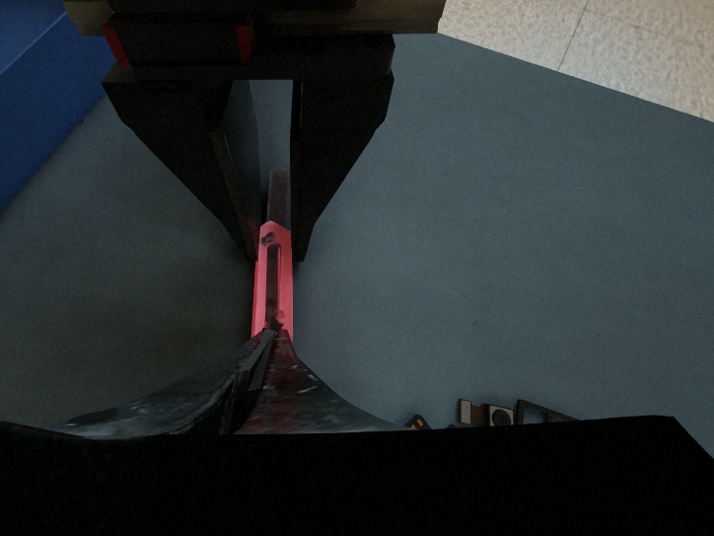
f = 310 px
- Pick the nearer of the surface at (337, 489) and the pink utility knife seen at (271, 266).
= surface at (337, 489)
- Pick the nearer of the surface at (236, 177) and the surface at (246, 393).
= surface at (246, 393)
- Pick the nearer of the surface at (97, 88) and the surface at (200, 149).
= surface at (200, 149)
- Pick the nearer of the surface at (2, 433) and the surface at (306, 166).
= surface at (2, 433)
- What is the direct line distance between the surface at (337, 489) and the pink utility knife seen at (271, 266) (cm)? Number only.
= 8.4
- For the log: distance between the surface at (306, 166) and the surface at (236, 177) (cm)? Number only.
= 2.4
